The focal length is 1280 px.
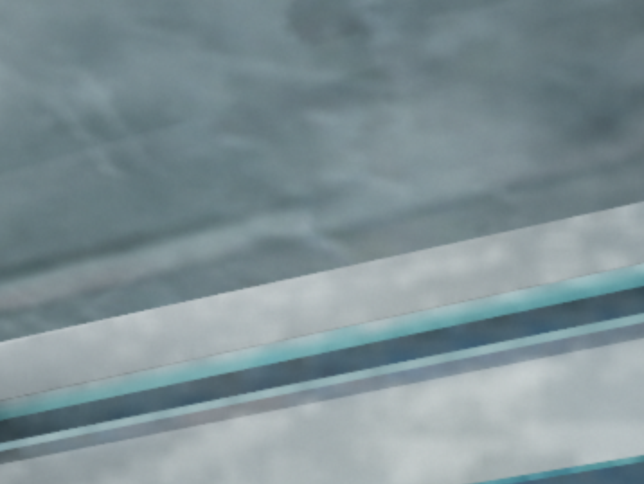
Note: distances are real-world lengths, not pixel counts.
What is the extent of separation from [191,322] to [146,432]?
2.1 centimetres

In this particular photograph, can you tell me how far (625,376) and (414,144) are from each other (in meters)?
0.04

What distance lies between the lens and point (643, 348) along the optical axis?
126mm

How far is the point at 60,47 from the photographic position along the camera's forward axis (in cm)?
10.3

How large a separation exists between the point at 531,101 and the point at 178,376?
2.43 inches

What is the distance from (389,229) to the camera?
4.46 inches

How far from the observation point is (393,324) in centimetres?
13.6

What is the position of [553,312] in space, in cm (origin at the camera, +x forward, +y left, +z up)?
(13.3, -2.4, -0.7)

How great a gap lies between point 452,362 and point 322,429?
0.02m

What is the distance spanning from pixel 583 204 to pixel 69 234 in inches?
1.82

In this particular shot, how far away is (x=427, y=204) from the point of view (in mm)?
111

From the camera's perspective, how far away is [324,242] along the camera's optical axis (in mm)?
115

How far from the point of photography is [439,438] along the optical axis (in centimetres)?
14.0

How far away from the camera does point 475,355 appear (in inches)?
5.16

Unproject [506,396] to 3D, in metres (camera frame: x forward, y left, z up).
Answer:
(0.134, -0.020, -0.016)

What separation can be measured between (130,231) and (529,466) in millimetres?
55

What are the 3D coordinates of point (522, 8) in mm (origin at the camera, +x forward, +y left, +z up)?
(96, -15, 17)

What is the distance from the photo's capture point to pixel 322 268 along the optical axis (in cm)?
11.8
